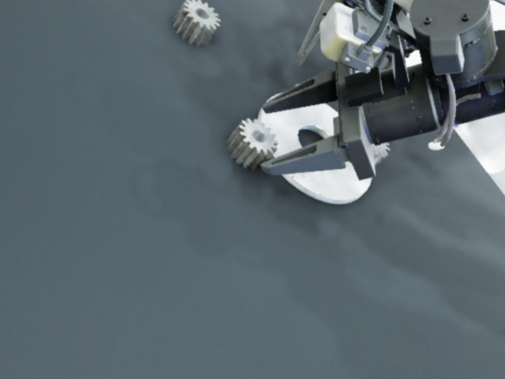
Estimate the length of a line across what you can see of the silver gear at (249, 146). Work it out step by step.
True size ~ 4.4 cm
Opposite edges: (236, 162), (265, 128)
Size in pixels = sqrt((265 - 236)**2 + (162 - 128)**2) = 45 px
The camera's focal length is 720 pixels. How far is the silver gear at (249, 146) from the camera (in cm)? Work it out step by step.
Depth = focal length * true size / size in pixels = 720 * 4.4 / 45 = 70.4 cm
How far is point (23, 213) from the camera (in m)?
0.525
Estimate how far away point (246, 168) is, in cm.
67.7
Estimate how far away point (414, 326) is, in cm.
68.0
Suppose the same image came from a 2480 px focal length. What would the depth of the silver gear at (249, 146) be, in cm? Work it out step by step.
Depth = focal length * true size / size in pixels = 2480 * 4.4 / 45 = 242.5 cm
